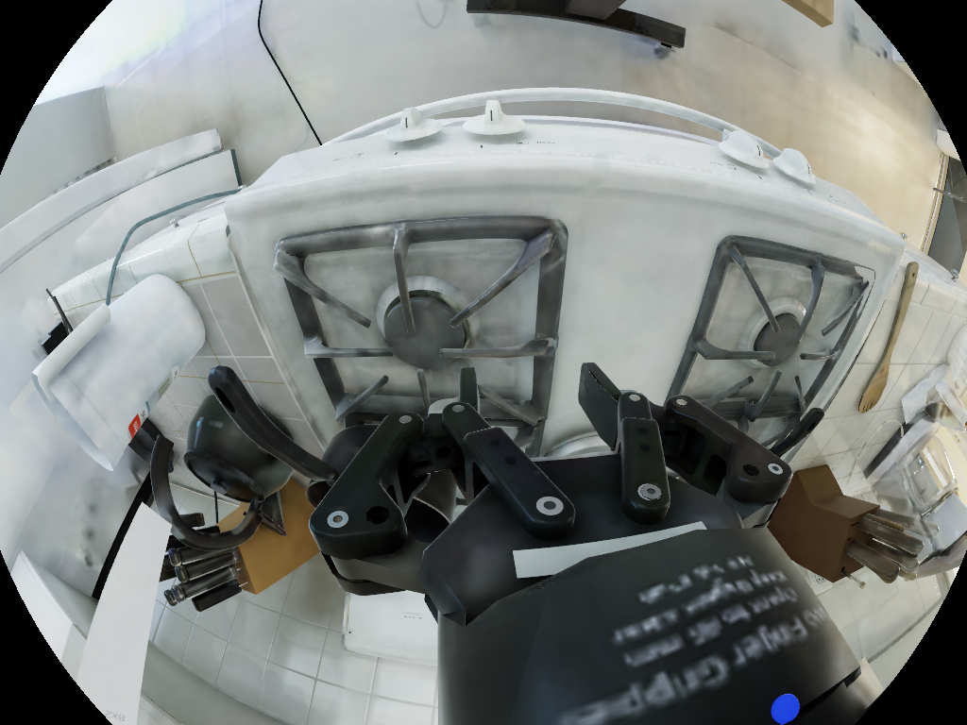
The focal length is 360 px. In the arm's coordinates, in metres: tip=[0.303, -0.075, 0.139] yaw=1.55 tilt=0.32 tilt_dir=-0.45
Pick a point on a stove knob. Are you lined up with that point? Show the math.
Stove knob: at (798, 166)
Spot straight below the gripper: (522, 256)
Error right in the image: about 0.293 m
Error up in the image: about 0.133 m
Image right, in the arm's axes = (cos(yaw), sin(yaw)) = (cos(1.55), sin(1.55)) = (0.021, 1.000)
Image up, in the arm's axes = (-sin(yaw), cos(yaw)) = (-1.000, 0.021)
Move = error right * image right + error up * image up = 0.293 * (0.021, 1.000) + 0.133 * (-1.000, 0.021) = (-0.127, 0.296) m
Goal = tip + move = (0.303, -0.075) + (-0.127, 0.296) = (0.176, 0.221) m
Length of the move = sqrt((-0.127)^2 + 0.296^2) = 0.322 m
Lined up (within 0.02 m)? 0.322 >= 0.02, so no
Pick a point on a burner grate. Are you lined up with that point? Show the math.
Burner grate: at (550, 230)
Spot straight below the gripper: (522, 256)
Error right in the image: about 0.019 m
Error up in the image: about 0.031 m
Image right, in the arm's axes = (cos(yaw), sin(yaw)) = (cos(1.55), sin(1.55)) = (0.021, 1.000)
Image up, in the arm's axes = (-sin(yaw), cos(yaw)) = (-1.000, 0.021)
Move = error right * image right + error up * image up = 0.019 * (0.021, 1.000) + 0.031 * (-1.000, 0.021) = (-0.031, 0.020) m
Goal = tip + move = (0.303, -0.075) + (-0.031, 0.020) = (0.272, -0.055) m
Length of the move = sqrt((-0.031)^2 + 0.020^2) = 0.037 m
Lined up (within 0.02 m)? 0.037 >= 0.02, so no
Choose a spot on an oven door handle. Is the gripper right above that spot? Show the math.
Oven door handle: at (519, 93)
Spot straight below the gripper: (522, 256)
Error right in the image: about -0.005 m
Error up in the image: about 0.149 m
Image right, in the arm's axes = (cos(yaw), sin(yaw)) = (cos(1.55), sin(1.55)) = (0.021, 1.000)
Image up, in the arm's axes = (-sin(yaw), cos(yaw)) = (-1.000, 0.021)
Move = error right * image right + error up * image up = -0.005 * (0.021, 1.000) + 0.149 * (-1.000, 0.021) = (-0.149, -0.002) m
Goal = tip + move = (0.303, -0.075) + (-0.149, -0.002) = (0.154, -0.077) m
Length of the move = sqrt((-0.149)^2 + (-0.002)^2) = 0.149 m
Lined up (within 0.02 m)? 0.149 >= 0.02, so no
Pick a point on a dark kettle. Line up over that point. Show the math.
Dark kettle: at (214, 433)
Spot straight below the gripper: (522, 256)
Error right in the image: about -0.377 m
Error up in the image: about -0.187 m
Image right, in the arm's axes = (cos(yaw), sin(yaw)) = (cos(1.55), sin(1.55)) = (0.021, 1.000)
Image up, in the arm's axes = (-sin(yaw), cos(yaw)) = (-1.000, 0.021)
Move = error right * image right + error up * image up = -0.377 * (0.021, 1.000) + (-0.187) * (-1.000, 0.021) = (0.179, -0.381) m
Goal = tip + move = (0.303, -0.075) + (0.179, -0.381) = (0.482, -0.456) m
Length of the move = sqrt(0.179^2 + (-0.381)^2) = 0.421 m
Already lined up (within 0.02 m)? 0.421 >= 0.02, so no
